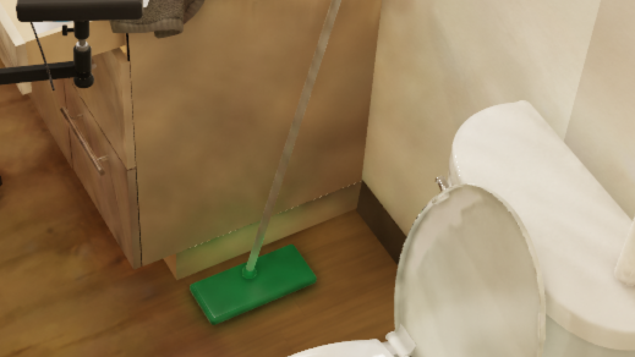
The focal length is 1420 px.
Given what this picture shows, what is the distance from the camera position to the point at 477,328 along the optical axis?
220.8 centimetres

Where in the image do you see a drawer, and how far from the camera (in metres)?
[110, 175], 2.810 metres

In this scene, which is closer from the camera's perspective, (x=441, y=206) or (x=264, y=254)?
(x=441, y=206)

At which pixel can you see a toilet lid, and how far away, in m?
(448,308), 2.269 m

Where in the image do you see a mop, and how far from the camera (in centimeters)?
(233, 298), 295.7 centimeters

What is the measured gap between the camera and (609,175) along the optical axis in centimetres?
222.8

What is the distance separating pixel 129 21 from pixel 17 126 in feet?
3.354

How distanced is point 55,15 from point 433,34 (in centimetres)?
83.4

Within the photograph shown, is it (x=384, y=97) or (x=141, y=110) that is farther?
(x=384, y=97)

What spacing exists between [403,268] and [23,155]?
47.26 inches

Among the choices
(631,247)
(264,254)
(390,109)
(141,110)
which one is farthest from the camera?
(264,254)

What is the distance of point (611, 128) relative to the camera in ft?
7.154

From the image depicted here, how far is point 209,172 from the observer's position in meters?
2.817

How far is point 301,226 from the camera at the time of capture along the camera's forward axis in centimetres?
311.0

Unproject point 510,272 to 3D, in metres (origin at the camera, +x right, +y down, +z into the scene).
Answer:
(0.285, 0.138, 2.095)

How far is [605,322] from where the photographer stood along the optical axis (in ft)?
6.599

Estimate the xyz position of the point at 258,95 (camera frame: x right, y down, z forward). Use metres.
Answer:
(-0.113, -0.159, 2.730)

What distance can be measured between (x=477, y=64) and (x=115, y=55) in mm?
634

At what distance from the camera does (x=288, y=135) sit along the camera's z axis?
2.861 metres

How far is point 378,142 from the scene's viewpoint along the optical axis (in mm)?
2958
